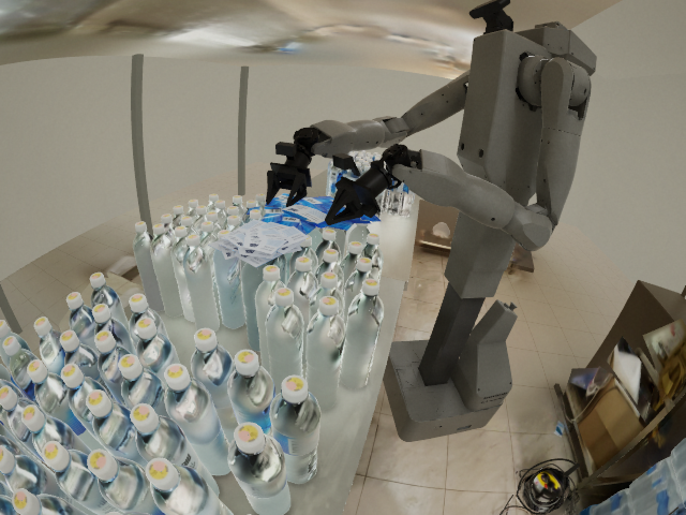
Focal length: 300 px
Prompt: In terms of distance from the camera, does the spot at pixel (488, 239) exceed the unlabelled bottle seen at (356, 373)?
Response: yes

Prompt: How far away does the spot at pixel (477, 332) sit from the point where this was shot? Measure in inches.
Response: That's 48.9 inches.

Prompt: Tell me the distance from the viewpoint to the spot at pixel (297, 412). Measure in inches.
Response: Depth: 11.6 inches.

